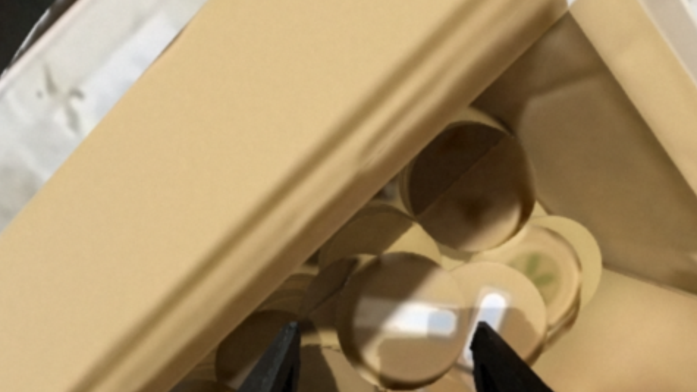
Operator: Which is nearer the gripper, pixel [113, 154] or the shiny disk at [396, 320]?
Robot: the shiny disk at [396, 320]
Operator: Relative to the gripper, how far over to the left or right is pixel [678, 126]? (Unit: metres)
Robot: right by 0.078m
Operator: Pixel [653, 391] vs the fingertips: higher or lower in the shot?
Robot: lower
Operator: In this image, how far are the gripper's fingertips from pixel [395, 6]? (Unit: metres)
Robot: approx. 0.108m
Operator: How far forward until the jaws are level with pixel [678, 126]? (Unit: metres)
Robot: approx. 0.013m
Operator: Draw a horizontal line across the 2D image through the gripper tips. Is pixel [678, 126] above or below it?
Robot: above
